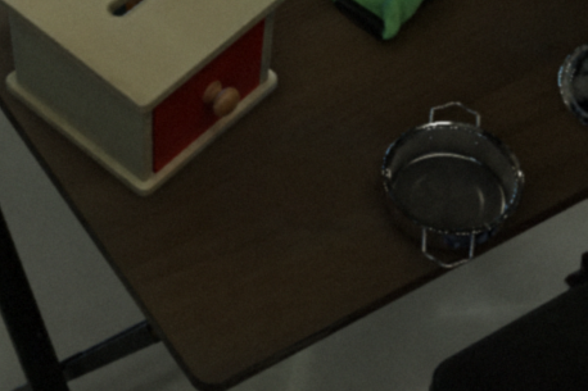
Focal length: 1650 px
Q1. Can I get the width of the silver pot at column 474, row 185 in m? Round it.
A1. 0.10

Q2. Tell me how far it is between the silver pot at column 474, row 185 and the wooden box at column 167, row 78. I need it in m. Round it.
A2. 0.25

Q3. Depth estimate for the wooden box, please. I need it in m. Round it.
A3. 1.11

